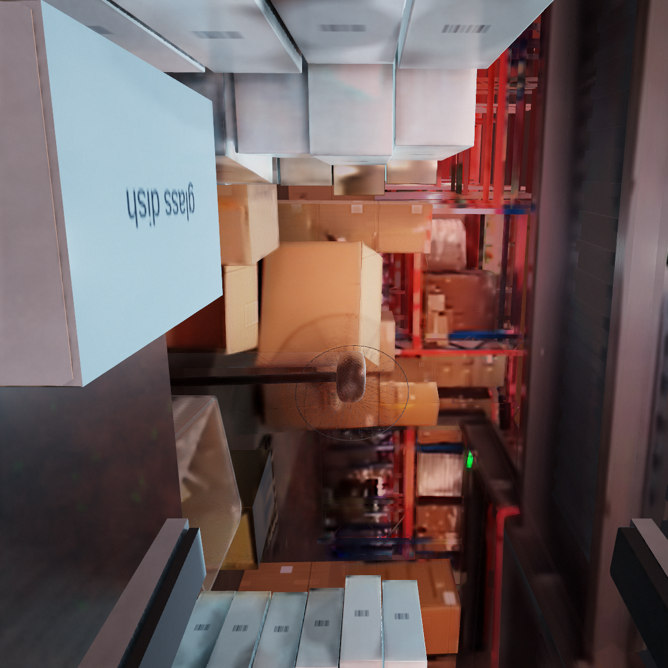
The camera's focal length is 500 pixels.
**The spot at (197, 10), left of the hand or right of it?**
left

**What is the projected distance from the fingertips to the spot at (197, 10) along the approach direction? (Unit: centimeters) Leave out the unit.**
17.9

